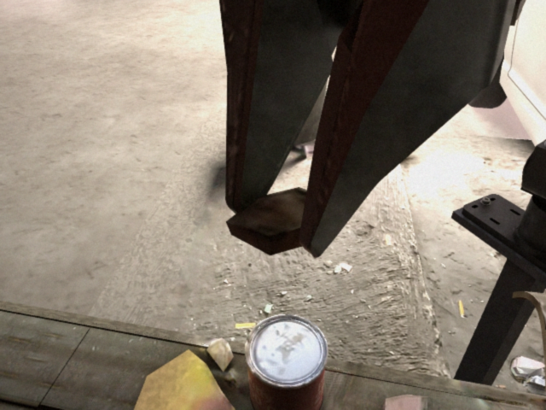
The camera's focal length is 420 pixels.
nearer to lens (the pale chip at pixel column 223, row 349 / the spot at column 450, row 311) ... the pale chip at pixel column 223, row 349
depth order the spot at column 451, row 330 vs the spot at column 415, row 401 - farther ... the spot at column 451, row 330
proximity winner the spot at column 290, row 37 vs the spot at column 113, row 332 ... the spot at column 290, row 37
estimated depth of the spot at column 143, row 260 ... 152.0 cm
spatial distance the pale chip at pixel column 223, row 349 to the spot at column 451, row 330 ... 113.9 cm
